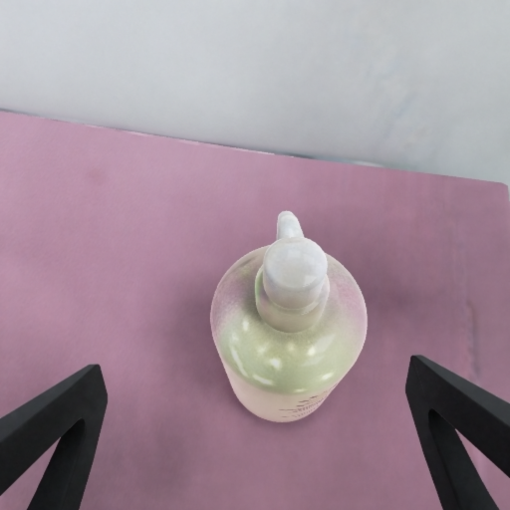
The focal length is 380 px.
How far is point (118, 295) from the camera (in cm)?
33.6
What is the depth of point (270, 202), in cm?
38.0
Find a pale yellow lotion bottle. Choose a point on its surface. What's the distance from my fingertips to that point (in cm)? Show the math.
Where the fingertips would meet: pixel (255, 375), depth: about 11.3 cm
Pale yellow lotion bottle: pixel (290, 333), depth: about 17.5 cm
Forward = object depth - fingertip depth = 17.5 - 11.3 = 6.2 cm
Right of the fingertips: about 1.6 cm
Down from the fingertips: about 0.0 cm
Straight-line distance = sqrt(forward^2 + right^2 + down^2) = sqrt(6.2^2 + 1.6^2 + 0.0^2) = 6.4 cm
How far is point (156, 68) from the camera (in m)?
0.368
